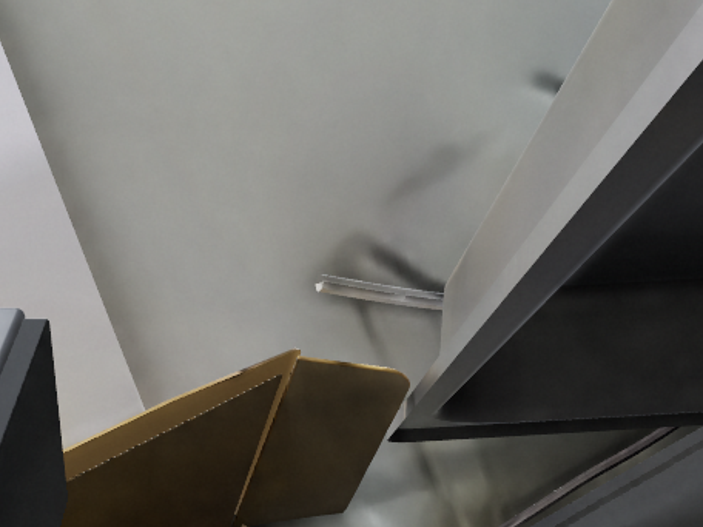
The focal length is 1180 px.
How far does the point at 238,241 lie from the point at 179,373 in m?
0.070

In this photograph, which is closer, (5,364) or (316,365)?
(5,364)

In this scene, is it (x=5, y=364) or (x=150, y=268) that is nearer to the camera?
(x=5, y=364)

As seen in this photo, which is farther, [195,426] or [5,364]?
[195,426]

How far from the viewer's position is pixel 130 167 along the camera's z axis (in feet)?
1.804

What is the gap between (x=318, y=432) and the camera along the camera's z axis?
1.562 feet

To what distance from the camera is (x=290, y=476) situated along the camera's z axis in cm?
52.0

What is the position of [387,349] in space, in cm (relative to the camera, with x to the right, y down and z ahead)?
(1.8, 4.4, 60.9)

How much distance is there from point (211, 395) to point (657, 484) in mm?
321

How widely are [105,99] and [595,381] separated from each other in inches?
10.37

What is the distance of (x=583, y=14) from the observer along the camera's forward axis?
2.167 feet

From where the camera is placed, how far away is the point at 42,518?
5.52 inches

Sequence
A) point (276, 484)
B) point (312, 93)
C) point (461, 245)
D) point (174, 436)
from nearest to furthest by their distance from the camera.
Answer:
1. point (174, 436)
2. point (276, 484)
3. point (312, 93)
4. point (461, 245)

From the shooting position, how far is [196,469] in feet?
1.482

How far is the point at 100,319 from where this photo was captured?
491 mm

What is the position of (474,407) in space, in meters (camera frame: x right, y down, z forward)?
(0.056, 0.065, 0.542)

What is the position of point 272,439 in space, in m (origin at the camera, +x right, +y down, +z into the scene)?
(-0.032, 0.070, 0.473)

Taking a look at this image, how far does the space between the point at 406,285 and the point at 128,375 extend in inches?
6.85

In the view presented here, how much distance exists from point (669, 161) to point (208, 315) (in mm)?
394

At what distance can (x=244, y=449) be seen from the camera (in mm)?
466

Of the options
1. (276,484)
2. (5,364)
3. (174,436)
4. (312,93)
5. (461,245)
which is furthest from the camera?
(461,245)

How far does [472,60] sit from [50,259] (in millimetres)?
262

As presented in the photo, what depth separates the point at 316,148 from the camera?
591 millimetres
